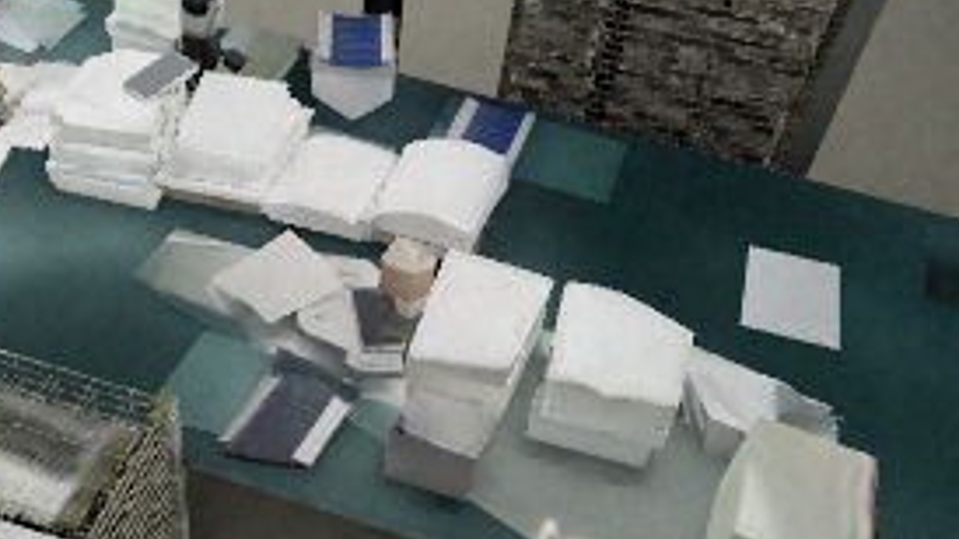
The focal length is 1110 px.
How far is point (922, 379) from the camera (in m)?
2.038
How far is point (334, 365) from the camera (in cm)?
192.7
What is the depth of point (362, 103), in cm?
240.9
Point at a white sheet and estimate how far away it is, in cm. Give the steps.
Position in the image: (771, 288)
Endpoints: (745, 286), (839, 308)
Size in pixels = sqrt((839 - 745)**2 + (308 - 286)**2) = 97 px
Real size ~ 18.3 cm
Distance from the camera = focal length * real size / size in pixels = 1110 * 18.3 / 97 = 209.4 cm
